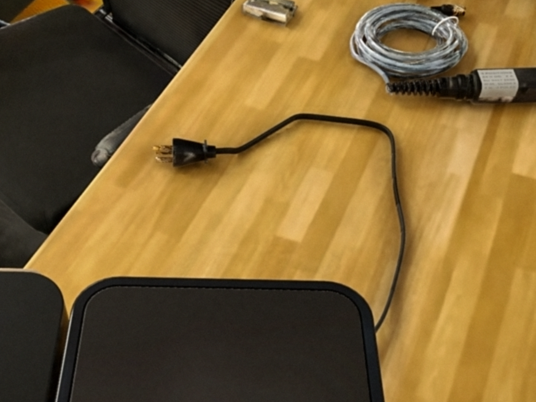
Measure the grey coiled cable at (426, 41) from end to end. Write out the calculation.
True size ≈ 14.1 cm
Edge pixels: (355, 41), (467, 41)
Size in the image = 467 − 355 = 112 px
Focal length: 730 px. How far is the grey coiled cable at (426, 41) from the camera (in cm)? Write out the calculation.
Distance = focal length × true size / size in the image = 730 × 14.1 / 112 = 91.9 cm
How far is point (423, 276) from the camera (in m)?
0.70
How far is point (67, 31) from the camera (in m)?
1.34
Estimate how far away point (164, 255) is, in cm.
70.8
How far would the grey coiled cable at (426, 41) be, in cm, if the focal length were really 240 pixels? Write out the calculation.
Distance = focal length × true size / size in the image = 240 × 14.1 / 112 = 30.2 cm
